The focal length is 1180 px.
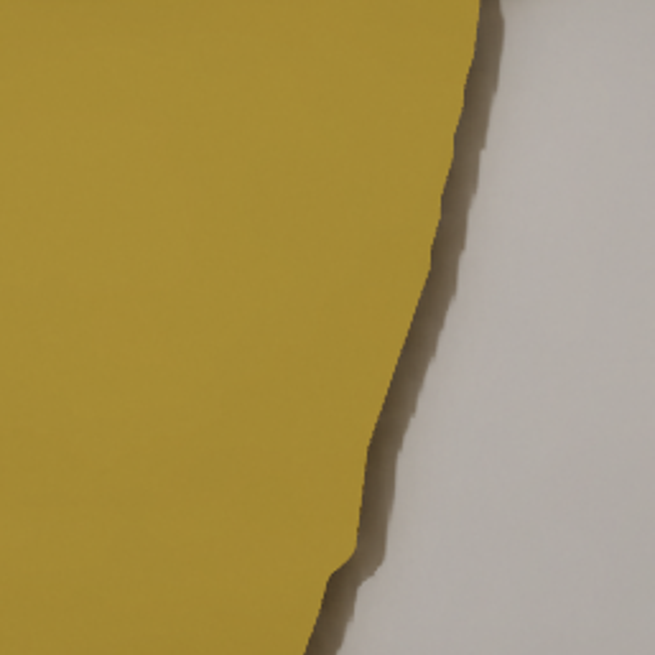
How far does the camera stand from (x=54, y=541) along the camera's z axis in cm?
14.6

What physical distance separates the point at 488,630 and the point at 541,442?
25 mm

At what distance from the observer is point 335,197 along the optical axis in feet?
0.495

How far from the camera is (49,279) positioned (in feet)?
0.489

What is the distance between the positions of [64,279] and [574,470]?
0.229 feet

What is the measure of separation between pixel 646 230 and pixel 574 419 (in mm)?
26

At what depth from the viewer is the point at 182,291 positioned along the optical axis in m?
0.149

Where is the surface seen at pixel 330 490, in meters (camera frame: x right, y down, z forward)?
(0.000, 0.020, 0.147)

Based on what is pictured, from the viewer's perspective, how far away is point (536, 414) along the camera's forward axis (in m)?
0.155

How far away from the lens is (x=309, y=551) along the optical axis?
0.481ft

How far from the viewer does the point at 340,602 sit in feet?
0.500

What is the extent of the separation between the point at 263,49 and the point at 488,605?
7.7 cm

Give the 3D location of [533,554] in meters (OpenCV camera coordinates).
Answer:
(0.026, 0.029, 0.154)

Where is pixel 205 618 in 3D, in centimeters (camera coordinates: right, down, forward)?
(-1.5, 3.6, 14.6)

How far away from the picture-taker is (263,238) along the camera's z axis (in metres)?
0.150

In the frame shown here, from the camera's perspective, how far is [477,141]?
0.520ft
